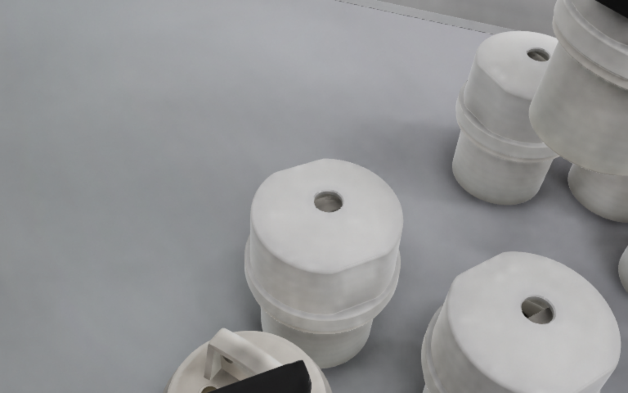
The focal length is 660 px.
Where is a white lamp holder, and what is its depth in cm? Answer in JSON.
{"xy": [348, 273], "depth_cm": 18.6}
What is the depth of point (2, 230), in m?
0.26
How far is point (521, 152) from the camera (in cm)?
25.6
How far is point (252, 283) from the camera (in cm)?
20.4
